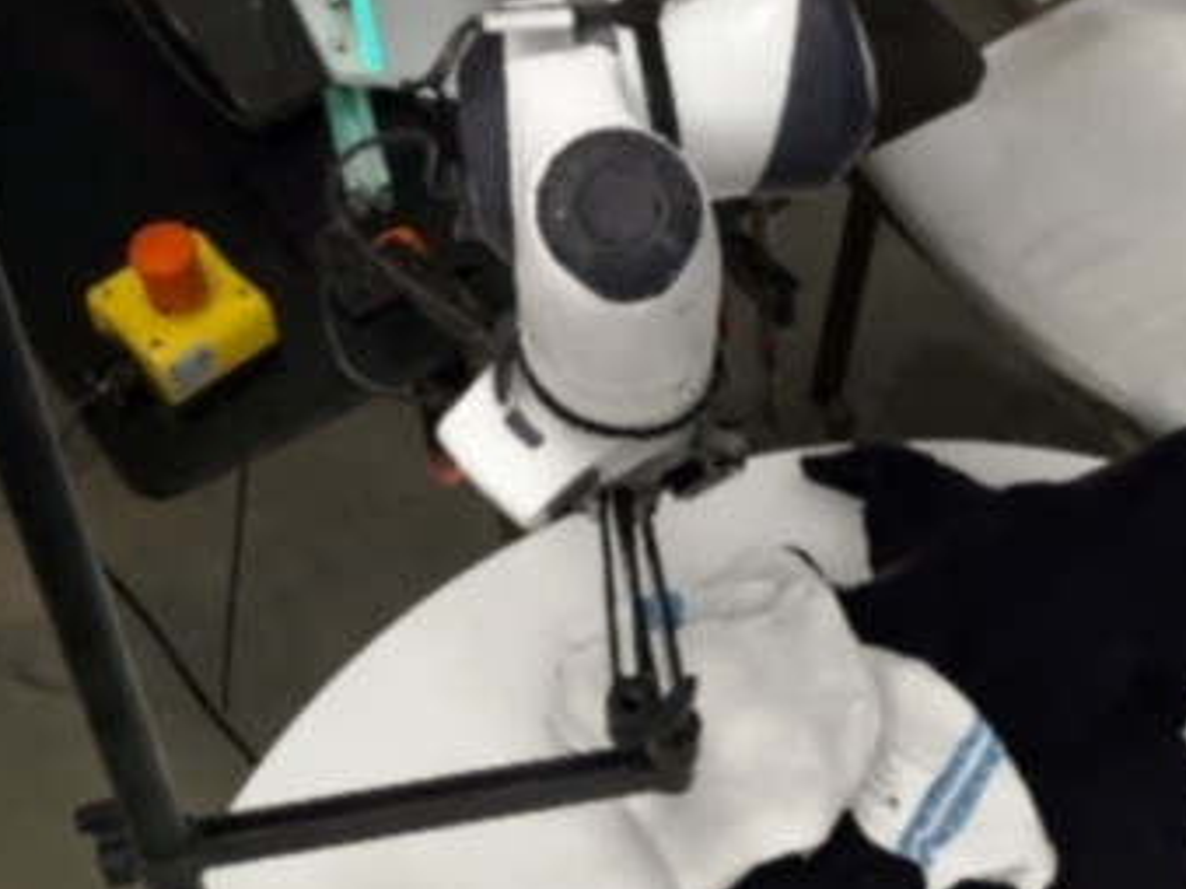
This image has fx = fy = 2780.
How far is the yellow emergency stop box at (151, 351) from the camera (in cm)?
155.6
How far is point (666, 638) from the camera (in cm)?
142.8
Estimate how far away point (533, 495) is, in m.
1.238
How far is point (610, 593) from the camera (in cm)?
140.4
